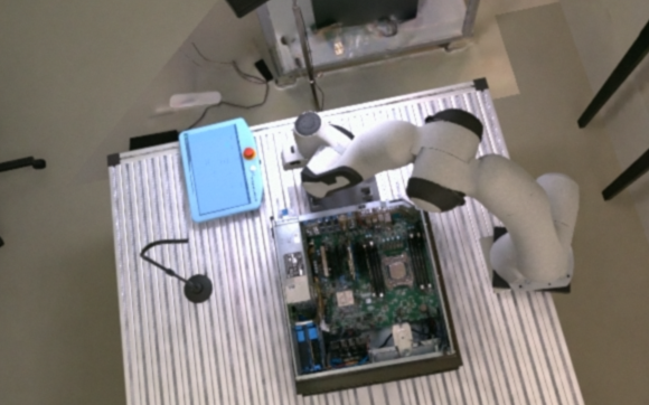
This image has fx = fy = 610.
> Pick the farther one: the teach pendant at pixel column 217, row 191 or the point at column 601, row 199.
the point at column 601, row 199
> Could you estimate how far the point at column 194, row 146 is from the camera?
1.88 m
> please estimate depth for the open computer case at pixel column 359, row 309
1.71 m
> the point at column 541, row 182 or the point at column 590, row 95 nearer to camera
the point at column 541, row 182
